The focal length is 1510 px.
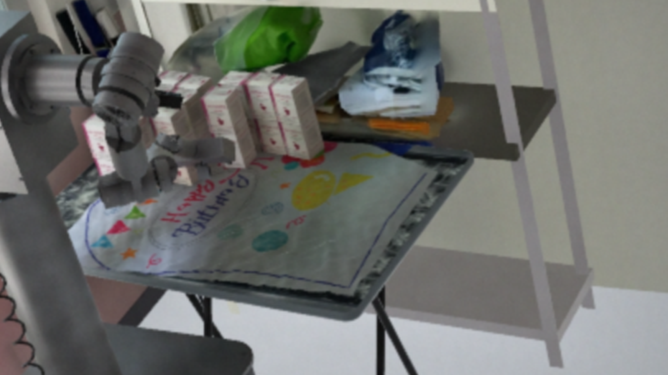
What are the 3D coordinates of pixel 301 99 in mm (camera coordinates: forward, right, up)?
(3419, -73, 200)

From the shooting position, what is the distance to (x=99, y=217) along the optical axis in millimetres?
3470

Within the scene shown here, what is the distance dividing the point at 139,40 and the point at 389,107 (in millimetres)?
1015

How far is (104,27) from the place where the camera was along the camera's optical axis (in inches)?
156.95

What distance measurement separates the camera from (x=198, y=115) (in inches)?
137.76

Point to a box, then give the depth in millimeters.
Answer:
(303,142), 3459 millimeters

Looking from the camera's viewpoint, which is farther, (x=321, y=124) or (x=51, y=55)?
(x=321, y=124)

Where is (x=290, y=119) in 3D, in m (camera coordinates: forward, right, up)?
(3.441, -0.100, 0.156)

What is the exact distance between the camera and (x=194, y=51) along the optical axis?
3770mm

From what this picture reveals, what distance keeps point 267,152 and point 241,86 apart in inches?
7.21

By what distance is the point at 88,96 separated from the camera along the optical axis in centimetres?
263.0

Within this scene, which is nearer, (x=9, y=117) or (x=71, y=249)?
(x=9, y=117)

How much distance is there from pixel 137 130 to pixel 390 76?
964mm

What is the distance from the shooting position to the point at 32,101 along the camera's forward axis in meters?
2.70

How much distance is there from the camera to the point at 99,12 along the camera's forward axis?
13.018ft

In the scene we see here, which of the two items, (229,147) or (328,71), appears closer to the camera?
(229,147)

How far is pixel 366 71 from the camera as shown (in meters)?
3.56

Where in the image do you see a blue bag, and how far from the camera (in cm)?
(385, 63), 353.9 cm

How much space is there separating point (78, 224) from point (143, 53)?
0.96 meters
